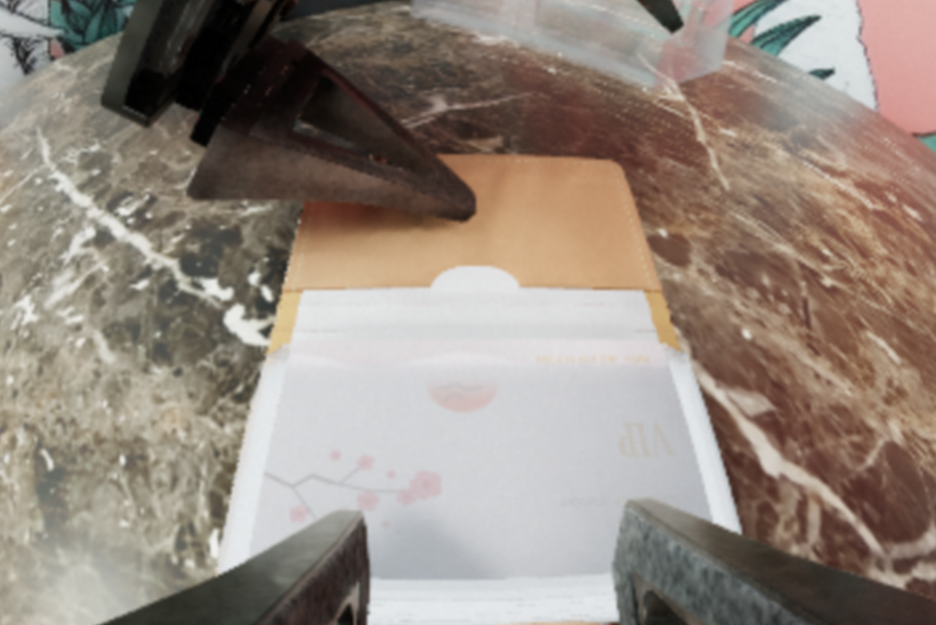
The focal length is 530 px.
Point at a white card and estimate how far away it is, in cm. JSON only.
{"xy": [466, 352], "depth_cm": 11.5}
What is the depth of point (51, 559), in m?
0.09
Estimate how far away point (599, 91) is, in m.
0.23
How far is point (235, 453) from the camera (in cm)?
11.2
